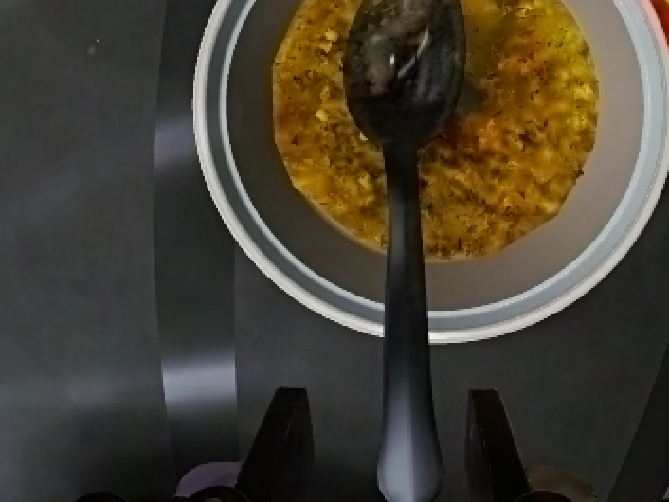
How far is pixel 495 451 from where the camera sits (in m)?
0.081

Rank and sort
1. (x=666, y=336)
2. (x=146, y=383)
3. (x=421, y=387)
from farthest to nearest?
1. (x=146, y=383)
2. (x=666, y=336)
3. (x=421, y=387)

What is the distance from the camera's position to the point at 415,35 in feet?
0.418

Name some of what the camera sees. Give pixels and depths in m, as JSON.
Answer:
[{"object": "dark utensil", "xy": [408, 86], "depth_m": 0.130}, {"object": "plastic bowl", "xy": [482, 294], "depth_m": 0.130}]

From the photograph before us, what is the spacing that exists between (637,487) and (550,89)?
16.8 centimetres

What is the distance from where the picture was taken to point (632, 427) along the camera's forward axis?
16.1cm

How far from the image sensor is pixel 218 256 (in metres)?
0.169

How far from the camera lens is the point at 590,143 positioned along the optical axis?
5.20 inches

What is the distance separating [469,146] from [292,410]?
0.086 meters

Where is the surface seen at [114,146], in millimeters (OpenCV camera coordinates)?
(-79, -38, 165)

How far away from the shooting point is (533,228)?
0.458ft

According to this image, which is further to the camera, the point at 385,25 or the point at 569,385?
the point at 569,385

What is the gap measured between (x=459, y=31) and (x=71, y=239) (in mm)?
155

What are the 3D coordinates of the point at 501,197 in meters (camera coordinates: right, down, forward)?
(0.048, -0.016, 0.138)

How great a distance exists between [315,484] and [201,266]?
0.325 feet

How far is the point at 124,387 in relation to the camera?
0.627ft

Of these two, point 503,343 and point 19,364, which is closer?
point 503,343

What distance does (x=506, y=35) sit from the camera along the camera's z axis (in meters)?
0.128
